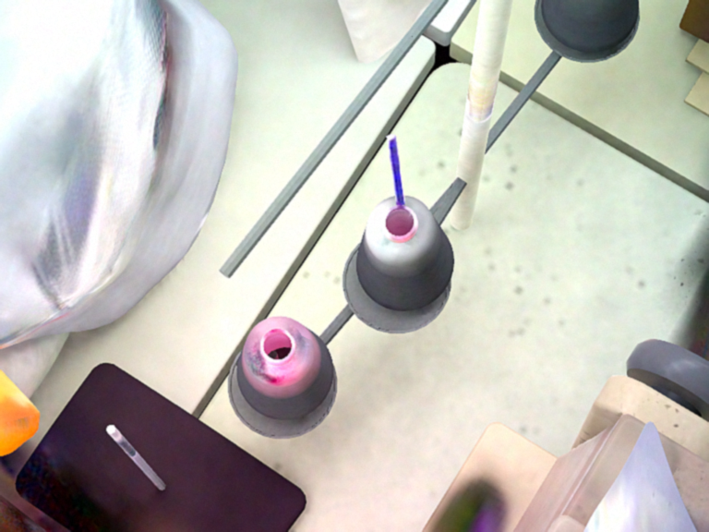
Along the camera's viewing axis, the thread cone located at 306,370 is 1.3m out.
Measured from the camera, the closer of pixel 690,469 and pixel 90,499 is pixel 690,469.
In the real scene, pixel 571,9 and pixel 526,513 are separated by 0.4m, point to point.
